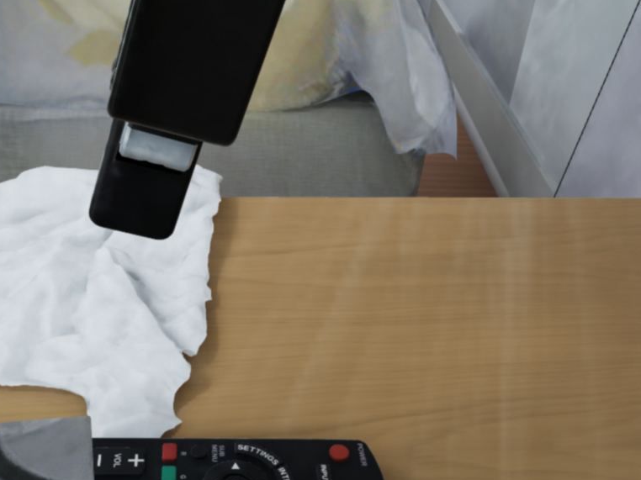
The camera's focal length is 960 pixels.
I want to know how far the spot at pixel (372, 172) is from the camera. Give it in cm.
About 138 cm.
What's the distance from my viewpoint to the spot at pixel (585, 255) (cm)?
About 53 cm.
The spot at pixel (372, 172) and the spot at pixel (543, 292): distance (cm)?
About 89 cm.
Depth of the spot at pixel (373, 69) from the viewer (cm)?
About 133 cm.
